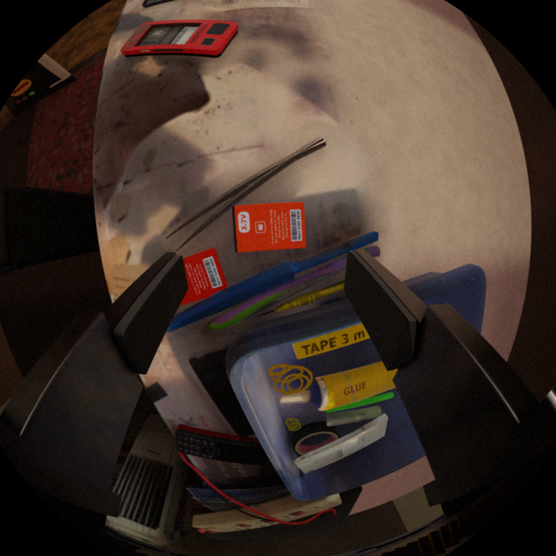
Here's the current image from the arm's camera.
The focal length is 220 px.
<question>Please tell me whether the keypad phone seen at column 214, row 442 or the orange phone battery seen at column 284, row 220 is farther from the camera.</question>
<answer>keypad phone</answer>
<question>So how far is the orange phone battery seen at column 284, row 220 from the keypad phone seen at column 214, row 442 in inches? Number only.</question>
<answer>9.3</answer>
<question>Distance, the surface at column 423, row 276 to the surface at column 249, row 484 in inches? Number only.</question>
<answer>13.0</answer>
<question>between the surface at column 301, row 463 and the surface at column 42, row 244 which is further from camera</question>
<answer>surface at column 42, row 244</answer>
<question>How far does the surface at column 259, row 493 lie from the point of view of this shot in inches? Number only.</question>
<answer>7.9</answer>
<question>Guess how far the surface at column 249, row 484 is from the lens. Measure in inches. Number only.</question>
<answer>8.3</answer>
